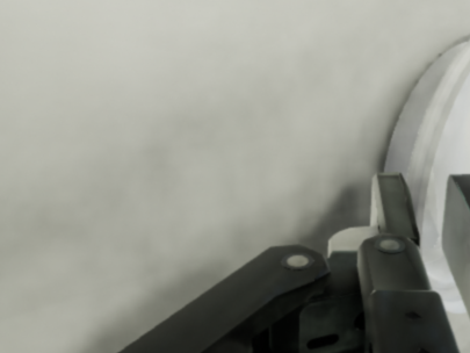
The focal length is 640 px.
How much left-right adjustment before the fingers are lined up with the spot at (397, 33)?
Left 7 millimeters

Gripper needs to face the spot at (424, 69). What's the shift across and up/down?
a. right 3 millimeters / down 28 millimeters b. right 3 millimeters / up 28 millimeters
b. right 3 millimeters / up 28 millimeters

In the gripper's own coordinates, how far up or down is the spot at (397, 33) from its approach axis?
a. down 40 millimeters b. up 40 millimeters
b. up 40 millimeters

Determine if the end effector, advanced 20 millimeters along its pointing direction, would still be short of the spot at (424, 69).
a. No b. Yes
b. Yes

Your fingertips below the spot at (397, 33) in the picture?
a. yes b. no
a. yes

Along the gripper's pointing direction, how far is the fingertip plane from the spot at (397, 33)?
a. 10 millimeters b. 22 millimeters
b. 22 millimeters

